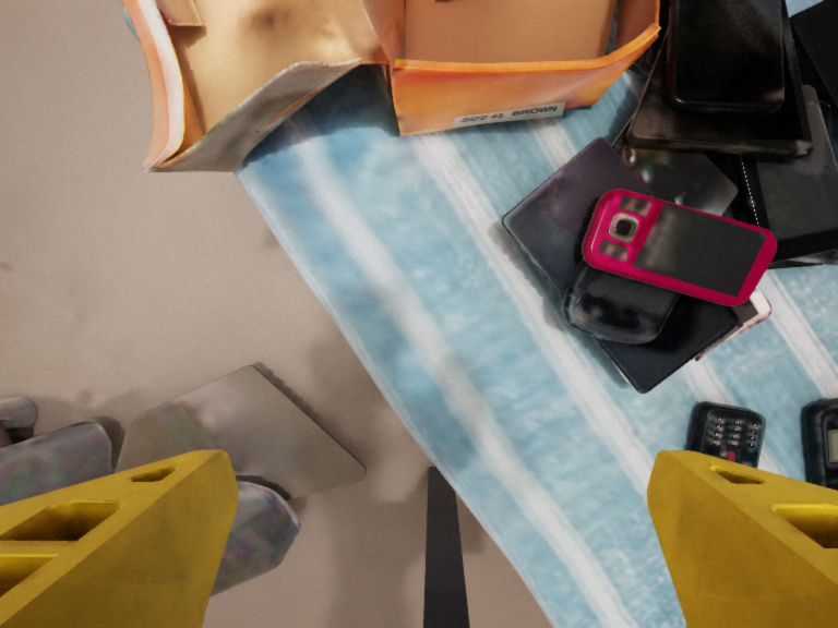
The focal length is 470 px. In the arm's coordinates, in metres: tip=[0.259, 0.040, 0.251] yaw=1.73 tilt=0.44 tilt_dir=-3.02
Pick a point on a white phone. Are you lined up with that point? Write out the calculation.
White phone: at (755, 302)
Going straight down, the gripper lands at: (434, 338)
Offset right in the picture ~ 0.217 m
Offset up in the picture ~ 0.024 m
Picture right, in the arm's axes = (cos(yaw), sin(yaw)) = (cos(1.73), sin(1.73)) = (-0.159, 0.987)
Picture up, in the arm's axes = (-sin(yaw), cos(yaw)) = (-0.987, -0.159)
Move = offset right * picture right + offset up * picture up = 0.217 * (-0.159, 0.987) + 0.024 * (-0.987, -0.159) = (-0.058, 0.210) m
Target = tip + move = (0.259, 0.040) + (-0.058, 0.210) = (0.201, 0.250) m
Length of the move = sqrt((-0.058)**2 + 0.210**2) = 0.218 m
Lined up (within 0.02 m)? 0.218 >= 0.02, so no
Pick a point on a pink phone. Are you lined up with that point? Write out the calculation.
Pink phone: at (683, 250)
Going straight down, the gripper lands at: (434, 338)
Offset right in the picture ~ 0.151 m
Offset up in the picture ~ 0.057 m
Picture right, in the arm's axes = (cos(yaw), sin(yaw)) = (cos(1.73), sin(1.73)) = (-0.159, 0.987)
Picture up, in the arm's axes = (-sin(yaw), cos(yaw)) = (-0.987, -0.159)
Move = offset right * picture right + offset up * picture up = 0.151 * (-0.159, 0.987) + 0.057 * (-0.987, -0.159) = (-0.080, 0.140) m
Target = tip + move = (0.259, 0.040) + (-0.080, 0.140) = (0.179, 0.180) m
Length of the move = sqrt((-0.080)**2 + 0.140**2) = 0.161 m
Lined up (within 0.02 m)? 0.161 >= 0.02, so no
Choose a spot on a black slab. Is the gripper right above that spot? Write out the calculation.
Black slab: at (746, 139)
Going straight down, the gripper lands at: (434, 338)
Offset right in the picture ~ 0.195 m
Offset up in the picture ~ 0.126 m
Picture right, in the arm's axes = (cos(yaw), sin(yaw)) = (cos(1.73), sin(1.73)) = (-0.159, 0.987)
Picture up, in the arm's axes = (-sin(yaw), cos(yaw)) = (-0.987, -0.159)
Move = offset right * picture right + offset up * picture up = 0.195 * (-0.159, 0.987) + 0.126 * (-0.987, -0.159) = (-0.155, 0.172) m
Target = tip + move = (0.259, 0.040) + (-0.155, 0.172) = (0.104, 0.212) m
Length of the move = sqrt((-0.155)**2 + 0.172**2) = 0.232 m
Lined up (within 0.02 m)? 0.232 >= 0.02, so no
